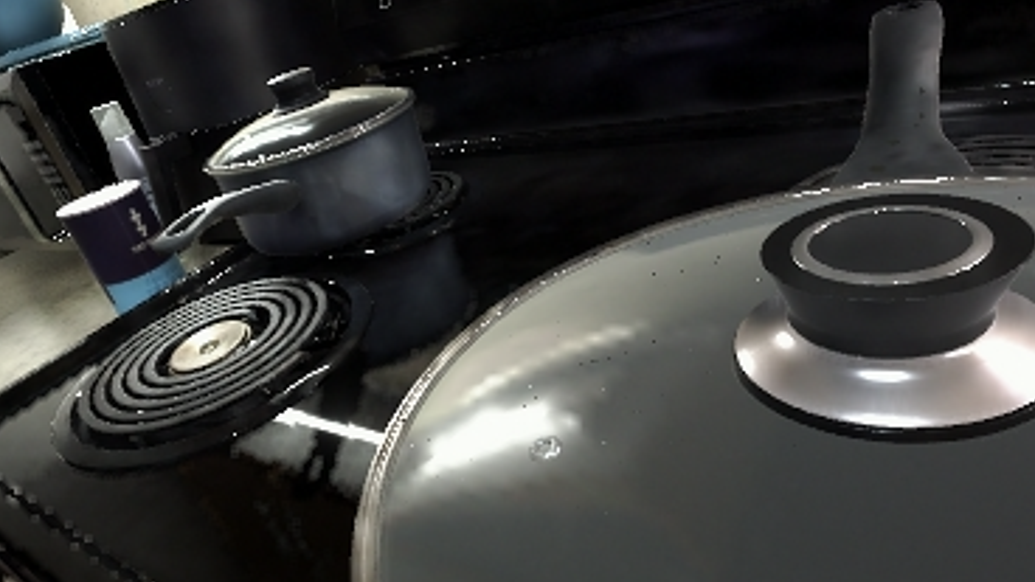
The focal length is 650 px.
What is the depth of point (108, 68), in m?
0.89
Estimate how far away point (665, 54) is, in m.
0.56
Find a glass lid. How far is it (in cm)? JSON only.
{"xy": [279, 139], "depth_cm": 51.5}
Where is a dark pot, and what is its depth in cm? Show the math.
Location: (302, 201)
Endpoints: (278, 163), (311, 252)
Apparent span = √((311 - 278)² + (252 - 163)²) = 95 px
Physical span ≈ 7.6 cm
Depth = focal length × physical span / apparent span = 650 × 7.6 / 95 = 52.0 cm
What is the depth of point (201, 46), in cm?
70.1
